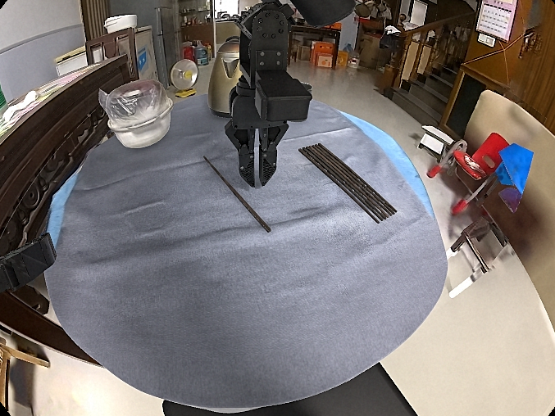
estimated depth of the white bowl at <153, 128>	49 cm
larger camera distance the spot at pixel <268, 161> or the spot at pixel <339, 164>	The spot at pixel <339, 164>
the spot at pixel <248, 92> observed depth	27 cm
the spot at pixel <275, 24> distance to camera	19 cm
the dark chopstick at <231, 188> distance from viewpoint	42 cm
sensor-to-clear plastic bag at <122, 103> distance	41 cm
the spot at pixel <160, 132> camera distance	51 cm
straight-line distance the spot at pixel <160, 132> to the clear plastic bag at <122, 103>	12 cm
